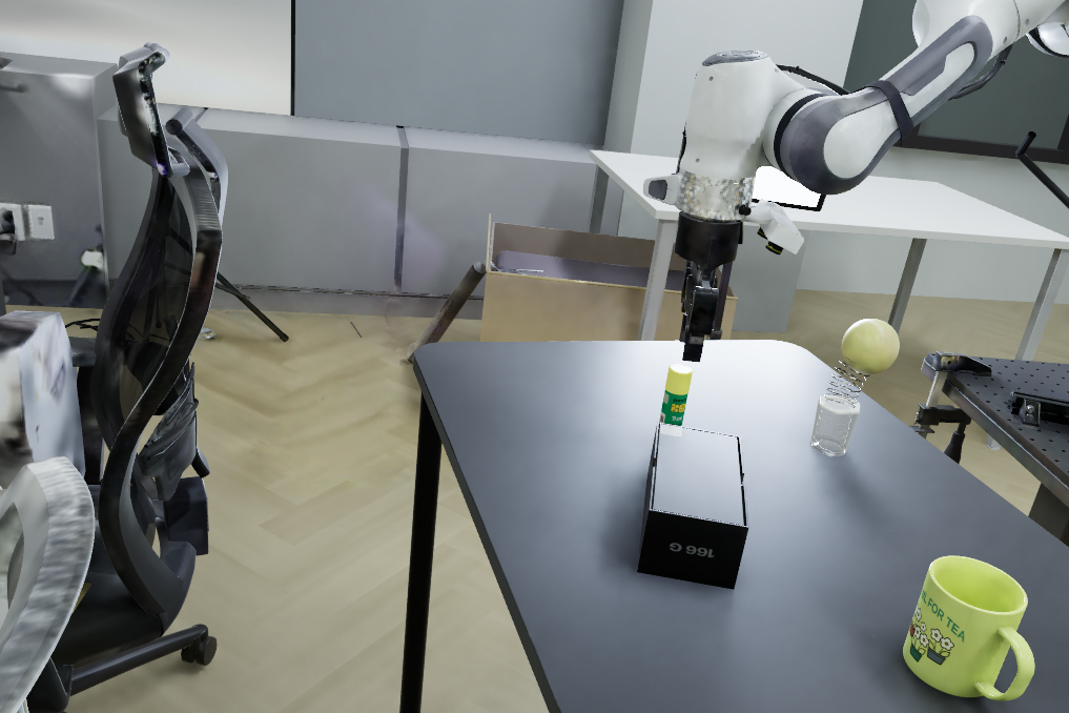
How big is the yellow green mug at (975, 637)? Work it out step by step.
Physical size ~ 12.2 cm
Opposite edges: (957, 696), (998, 569)
Apparent size = sqrt((998 - 957)**2 + (696 - 569)**2) = 133 px
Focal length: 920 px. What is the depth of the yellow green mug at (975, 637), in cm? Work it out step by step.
Distance = focal length * physical size / apparent size = 920 * 12.2 / 133 = 84.4 cm
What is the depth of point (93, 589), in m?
1.29
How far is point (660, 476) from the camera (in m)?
0.97
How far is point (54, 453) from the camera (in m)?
1.35
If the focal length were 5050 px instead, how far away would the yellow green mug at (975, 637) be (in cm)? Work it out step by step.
Distance = focal length * physical size / apparent size = 5050 * 12.2 / 133 = 463.2 cm
